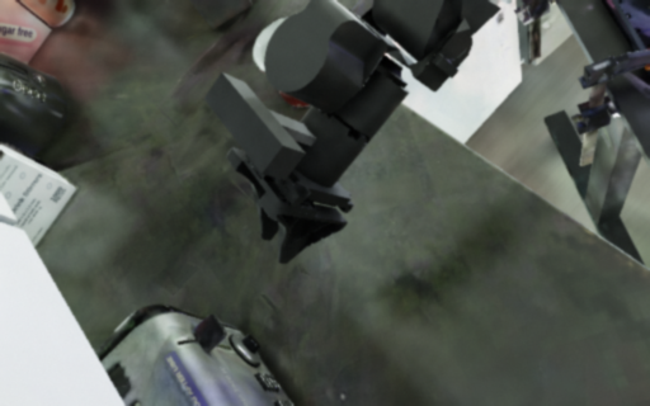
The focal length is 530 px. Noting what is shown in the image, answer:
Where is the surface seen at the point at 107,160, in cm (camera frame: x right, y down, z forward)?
(-37.7, -7.4, 92.0)

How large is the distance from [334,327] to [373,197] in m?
0.178

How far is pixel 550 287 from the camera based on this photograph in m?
0.590

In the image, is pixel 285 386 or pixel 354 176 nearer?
pixel 285 386

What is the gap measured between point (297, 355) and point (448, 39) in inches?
17.36

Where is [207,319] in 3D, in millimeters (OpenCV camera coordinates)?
(-125, 124, 567)

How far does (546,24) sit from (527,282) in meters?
0.905

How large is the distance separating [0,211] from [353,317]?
0.471 metres

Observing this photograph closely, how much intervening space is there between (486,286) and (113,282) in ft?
1.815

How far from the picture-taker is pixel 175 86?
3.025 ft

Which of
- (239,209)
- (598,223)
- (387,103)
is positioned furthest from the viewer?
(598,223)

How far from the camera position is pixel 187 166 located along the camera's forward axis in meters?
0.848

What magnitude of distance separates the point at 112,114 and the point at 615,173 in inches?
37.94

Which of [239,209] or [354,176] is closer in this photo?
[354,176]

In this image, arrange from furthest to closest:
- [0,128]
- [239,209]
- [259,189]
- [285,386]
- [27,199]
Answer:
1. [0,128]
2. [27,199]
3. [239,209]
4. [285,386]
5. [259,189]

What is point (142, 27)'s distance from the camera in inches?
39.88

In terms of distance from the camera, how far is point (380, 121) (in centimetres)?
42.8

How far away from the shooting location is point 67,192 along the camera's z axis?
0.911m

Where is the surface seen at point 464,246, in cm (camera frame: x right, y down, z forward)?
(16.8, 5.3, 64.1)

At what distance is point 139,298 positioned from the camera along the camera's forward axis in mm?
790

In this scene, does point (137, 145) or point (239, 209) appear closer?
point (239, 209)

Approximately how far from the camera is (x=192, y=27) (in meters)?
0.961

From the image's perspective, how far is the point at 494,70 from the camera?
1.350 metres
